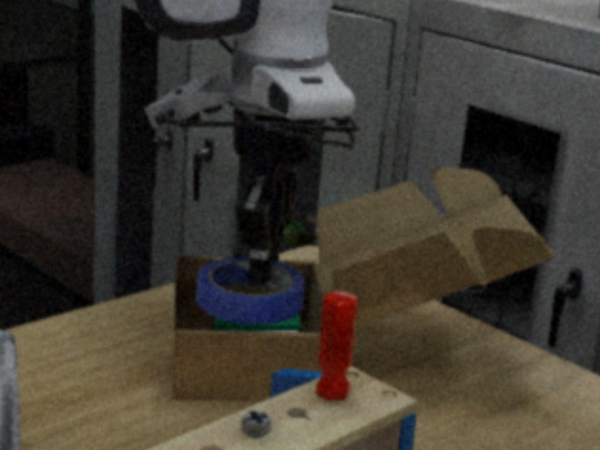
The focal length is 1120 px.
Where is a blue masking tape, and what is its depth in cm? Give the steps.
Location: (234, 312)
Endpoints: (197, 290), (303, 290)
Size in the image = 303 − 197 = 106 px
True size ≈ 9.9 cm
Depth = focal length × true size ÷ size in the image = 1120 × 9.9 ÷ 106 = 104.6 cm
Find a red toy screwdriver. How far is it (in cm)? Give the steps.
Location: (333, 318)
Endpoints: (332, 400), (341, 290)
Size in the image = √((341 − 332)² + (400 − 290)²) = 110 px
True size ≈ 8.2 cm
Depth = focal length × true size ÷ size in the image = 1120 × 8.2 ÷ 110 = 83.5 cm
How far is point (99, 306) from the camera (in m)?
1.218
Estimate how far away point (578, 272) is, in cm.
172.5
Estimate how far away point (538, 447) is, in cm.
99.9
